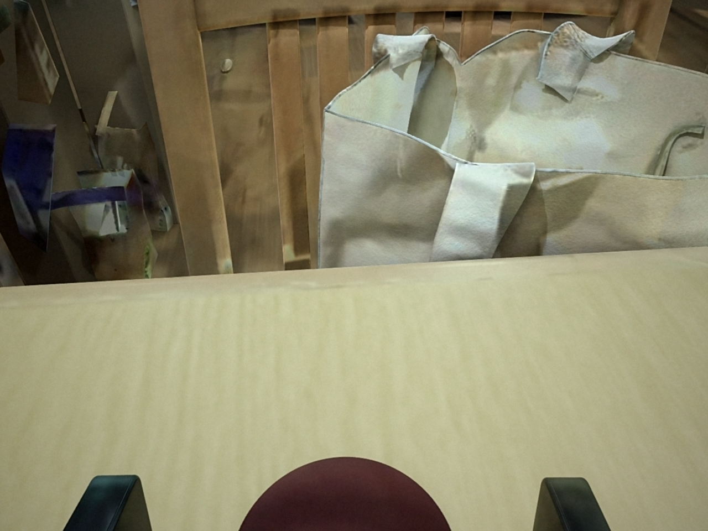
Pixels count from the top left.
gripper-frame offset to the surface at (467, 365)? In the end effector's own frame, reaching the surface at (467, 365) takes a move of 5.3 cm to the right, 6.1 cm down and 12.9 cm forward.
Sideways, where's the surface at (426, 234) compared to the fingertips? Relative to the jaws, the side-to-side position of the surface at (426, 234) is 5.0 cm to the right.
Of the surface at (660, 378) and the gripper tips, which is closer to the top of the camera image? The surface at (660, 378) is closer to the top edge than the gripper tips.
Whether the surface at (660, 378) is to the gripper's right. Yep
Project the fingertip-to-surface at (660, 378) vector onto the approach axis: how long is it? The forward offset of the surface at (660, 378) from the gripper's fingertips along the tool axis is 12.2 cm.
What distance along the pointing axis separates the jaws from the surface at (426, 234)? Along where the gripper points, the separation between its tips and the surface at (426, 234) is 26.4 cm.
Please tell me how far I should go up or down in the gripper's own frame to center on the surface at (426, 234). The gripper's vertical error to the surface at (426, 234), expressed in its own frame, is 5.1 cm down.
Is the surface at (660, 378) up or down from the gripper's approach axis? In the tool frame, pointing straight at the surface at (660, 378) requires the gripper to move down.
